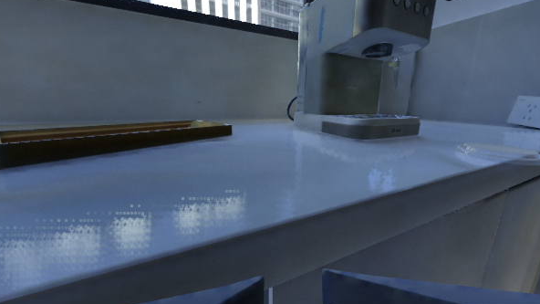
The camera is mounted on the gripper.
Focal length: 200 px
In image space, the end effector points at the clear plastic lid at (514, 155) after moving up.
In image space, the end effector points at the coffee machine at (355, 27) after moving up.
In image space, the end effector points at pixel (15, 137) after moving up.
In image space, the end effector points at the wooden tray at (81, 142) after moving up.
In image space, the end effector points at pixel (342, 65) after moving up.
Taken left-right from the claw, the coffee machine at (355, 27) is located 115 mm to the right.
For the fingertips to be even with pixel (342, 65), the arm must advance 316 mm.
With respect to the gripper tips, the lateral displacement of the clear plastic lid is 275 mm to the right.
